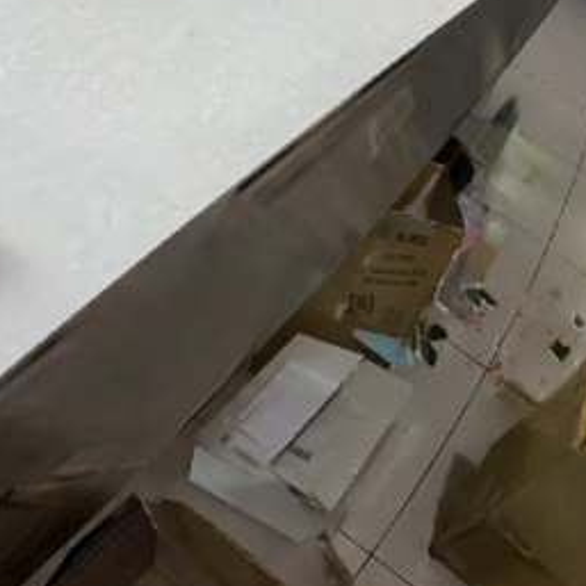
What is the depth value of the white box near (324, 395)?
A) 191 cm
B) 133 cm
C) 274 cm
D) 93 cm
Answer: D
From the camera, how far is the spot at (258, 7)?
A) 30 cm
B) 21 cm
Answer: A
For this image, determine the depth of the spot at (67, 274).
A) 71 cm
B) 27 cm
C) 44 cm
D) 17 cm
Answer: D
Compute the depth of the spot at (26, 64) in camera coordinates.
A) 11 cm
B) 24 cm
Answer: B
